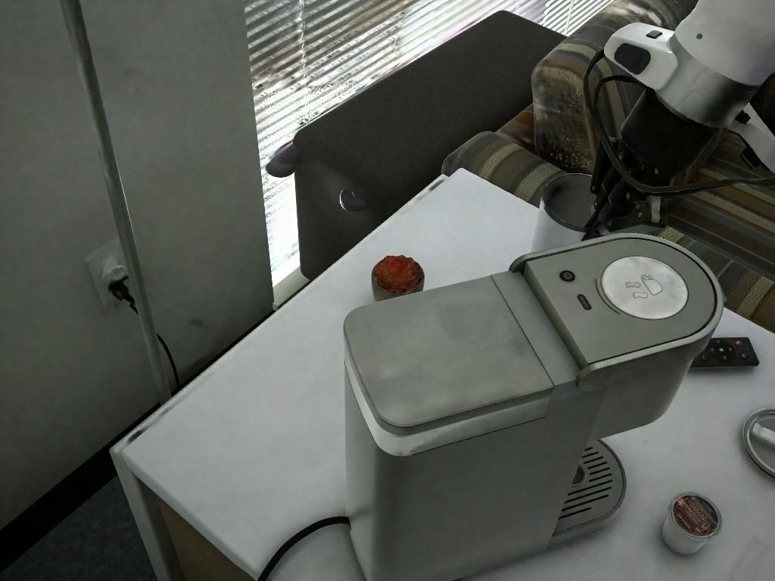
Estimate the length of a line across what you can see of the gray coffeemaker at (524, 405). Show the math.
Physical size: about 28.4 cm
Edges: (345, 462), (703, 349)
Size in the image = sqrt((703 - 345)^2 + (462 - 349)^2) = 375 px
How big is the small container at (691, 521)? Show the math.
Physical size: about 5.9 cm
Edges: (664, 538), (713, 503)
Size in the image = sqrt((713 - 664)^2 + (538 - 503)^2) = 60 px
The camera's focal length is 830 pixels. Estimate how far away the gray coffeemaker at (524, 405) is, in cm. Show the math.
Distance from the camera = focal length * physical size / size in the image = 830 * 28.4 / 375 = 62.9 cm
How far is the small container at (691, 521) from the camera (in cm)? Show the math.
Distance from the camera = focal length * physical size / size in the image = 830 * 5.9 / 60 = 81.6 cm
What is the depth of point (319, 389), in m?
0.911
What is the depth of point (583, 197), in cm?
93.4
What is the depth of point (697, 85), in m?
0.701
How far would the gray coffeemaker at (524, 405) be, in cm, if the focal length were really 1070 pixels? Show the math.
Distance from the camera = focal length * physical size / size in the image = 1070 * 28.4 / 375 = 81.0 cm
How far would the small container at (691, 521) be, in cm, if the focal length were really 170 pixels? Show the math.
Distance from the camera = focal length * physical size / size in the image = 170 * 5.9 / 60 = 16.7 cm
